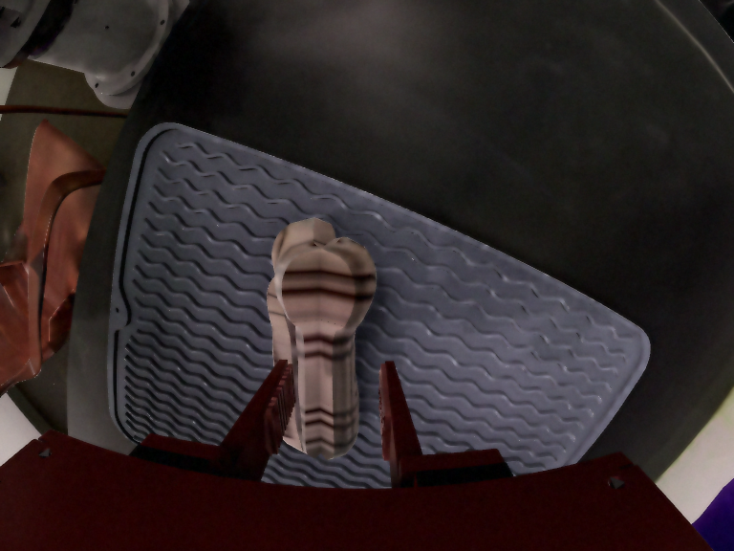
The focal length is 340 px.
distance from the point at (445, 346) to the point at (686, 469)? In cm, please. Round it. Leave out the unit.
31
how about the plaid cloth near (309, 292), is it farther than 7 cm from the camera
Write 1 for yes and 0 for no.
1
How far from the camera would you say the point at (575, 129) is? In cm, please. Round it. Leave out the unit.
17
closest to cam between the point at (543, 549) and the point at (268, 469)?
point at (543, 549)
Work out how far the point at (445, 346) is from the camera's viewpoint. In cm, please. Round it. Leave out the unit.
21
